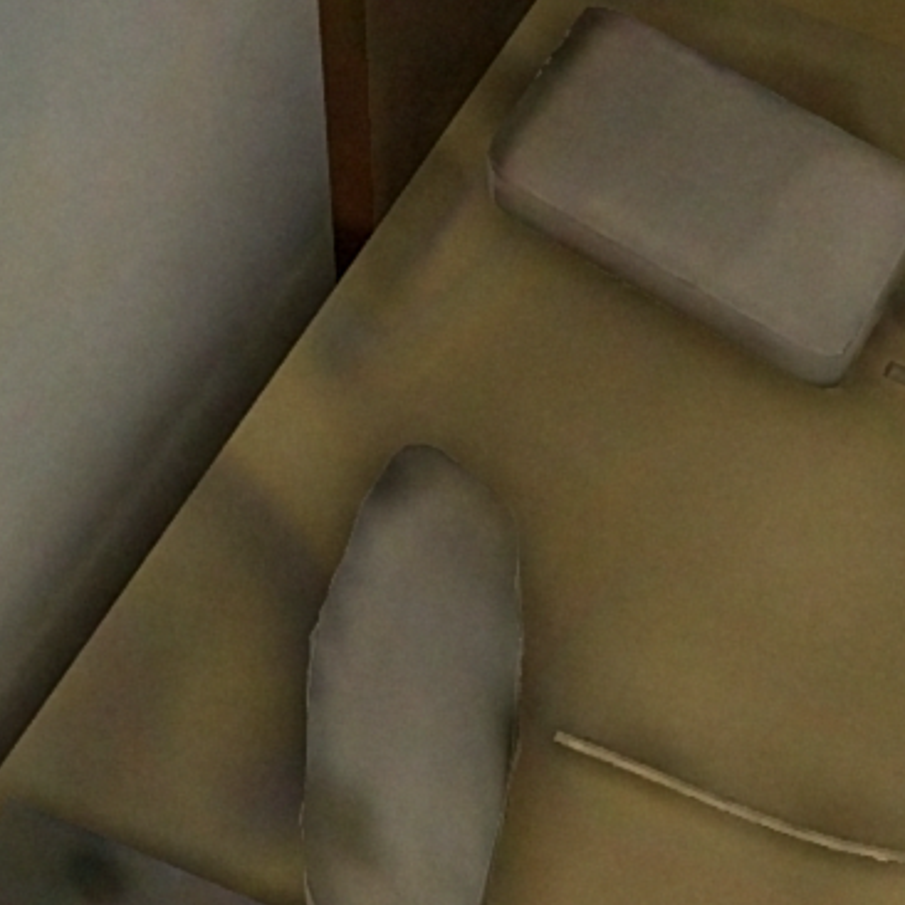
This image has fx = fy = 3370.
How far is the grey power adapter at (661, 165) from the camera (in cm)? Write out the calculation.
Actual size ≈ 12.7 cm
Endpoints: (526, 90), (892, 295)
Size in pixels = √((892 - 526)² + (295 - 90)²) = 420 px
Depth = focal length × actual size / size in pixels = 3370 × 12.7 / 420 = 101.9 cm
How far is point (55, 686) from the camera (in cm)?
99.0
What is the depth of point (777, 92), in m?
1.045
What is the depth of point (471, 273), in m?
1.010
